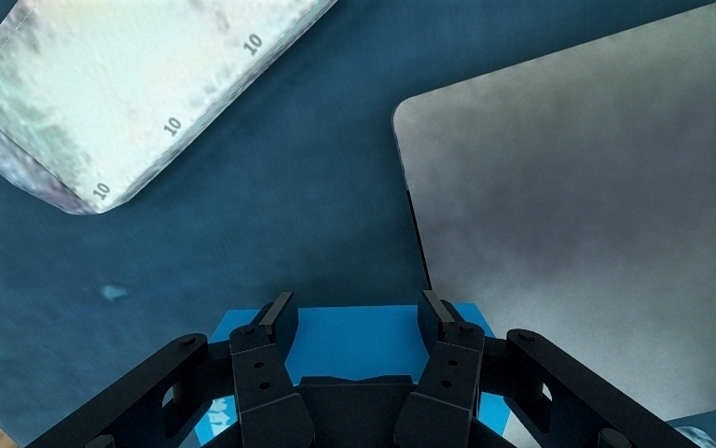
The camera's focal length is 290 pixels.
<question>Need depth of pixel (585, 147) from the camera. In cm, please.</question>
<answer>Around 15.7 centimetres.</answer>
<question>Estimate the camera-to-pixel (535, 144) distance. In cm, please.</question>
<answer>Around 15.5 centimetres.</answer>
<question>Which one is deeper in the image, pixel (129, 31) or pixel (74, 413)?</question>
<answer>Pixel (129, 31).</answer>
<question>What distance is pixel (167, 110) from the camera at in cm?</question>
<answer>Around 13.5 centimetres.</answer>
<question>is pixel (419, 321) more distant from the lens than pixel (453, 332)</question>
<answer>Yes.</answer>
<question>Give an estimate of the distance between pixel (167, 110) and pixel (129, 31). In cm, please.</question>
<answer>Around 3.3 centimetres.</answer>
